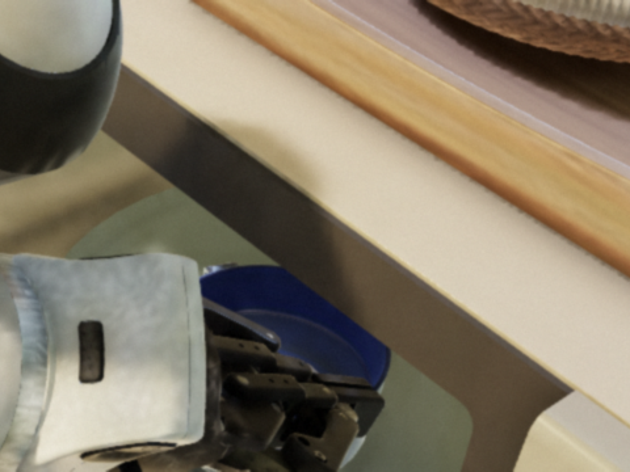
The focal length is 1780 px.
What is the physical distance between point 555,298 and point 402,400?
31.3cm

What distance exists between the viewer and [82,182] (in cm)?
98.1

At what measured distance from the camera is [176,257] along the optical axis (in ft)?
1.957

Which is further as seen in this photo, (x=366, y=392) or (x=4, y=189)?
(x=4, y=189)

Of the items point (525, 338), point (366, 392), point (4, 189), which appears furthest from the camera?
point (4, 189)

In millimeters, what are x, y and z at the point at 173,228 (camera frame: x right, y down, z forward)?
(-78, -4, 982)

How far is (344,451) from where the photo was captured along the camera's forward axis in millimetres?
706

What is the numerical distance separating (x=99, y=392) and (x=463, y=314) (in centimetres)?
12.4

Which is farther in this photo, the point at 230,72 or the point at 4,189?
the point at 4,189

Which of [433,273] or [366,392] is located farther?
[366,392]

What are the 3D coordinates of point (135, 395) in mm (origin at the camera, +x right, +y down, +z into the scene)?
(-59, 53, 586)

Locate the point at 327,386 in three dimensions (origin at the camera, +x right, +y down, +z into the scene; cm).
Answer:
(0.5, 6.4, 76.1)

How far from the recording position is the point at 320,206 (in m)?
0.618

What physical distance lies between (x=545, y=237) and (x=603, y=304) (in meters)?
0.037

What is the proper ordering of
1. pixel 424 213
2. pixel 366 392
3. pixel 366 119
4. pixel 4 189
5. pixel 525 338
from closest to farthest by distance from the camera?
pixel 525 338, pixel 424 213, pixel 366 119, pixel 366 392, pixel 4 189

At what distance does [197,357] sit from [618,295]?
14.4cm

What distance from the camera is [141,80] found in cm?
66.3

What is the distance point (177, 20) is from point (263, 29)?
40 millimetres

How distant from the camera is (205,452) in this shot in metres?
0.675

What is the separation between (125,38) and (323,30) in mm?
83

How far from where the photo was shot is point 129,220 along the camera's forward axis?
979 mm

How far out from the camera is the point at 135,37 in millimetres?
682

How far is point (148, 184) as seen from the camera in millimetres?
1019
